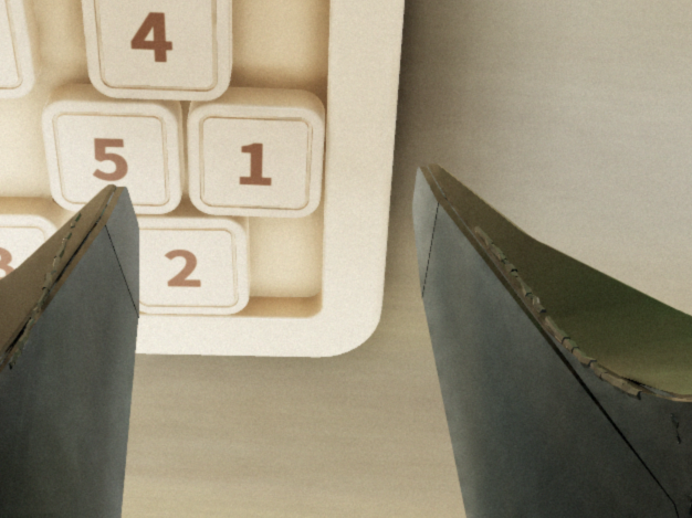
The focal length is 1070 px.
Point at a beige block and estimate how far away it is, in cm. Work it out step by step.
Position in the image: (132, 17)
Edges: (84, 32), (232, 32)
Apparent size = 232 - 84 = 148 px
Actual size ≈ 2.8 cm
Depth = focal length · actual size / apparent size = 1070 · 2.8 / 148 = 20.2 cm
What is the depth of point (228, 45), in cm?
20.5
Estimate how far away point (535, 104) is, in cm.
22.6
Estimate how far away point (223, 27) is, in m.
0.203
